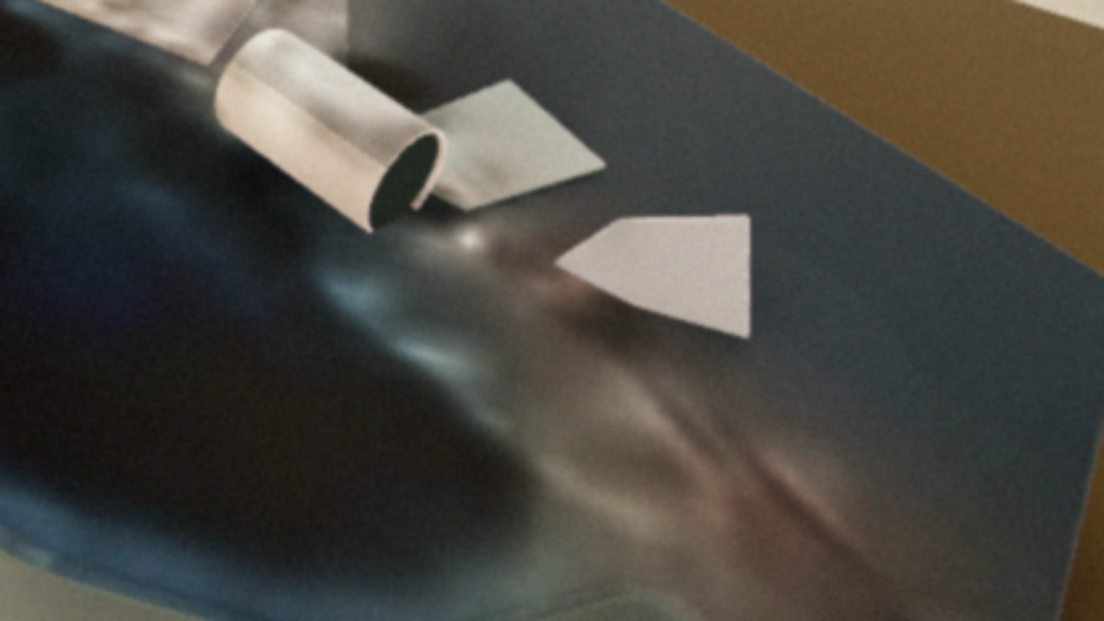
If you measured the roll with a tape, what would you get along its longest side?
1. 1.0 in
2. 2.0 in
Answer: 2. 2.0 in
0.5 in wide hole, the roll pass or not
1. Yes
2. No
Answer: 2. No
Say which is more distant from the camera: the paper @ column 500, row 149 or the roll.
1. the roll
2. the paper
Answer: 2. the paper
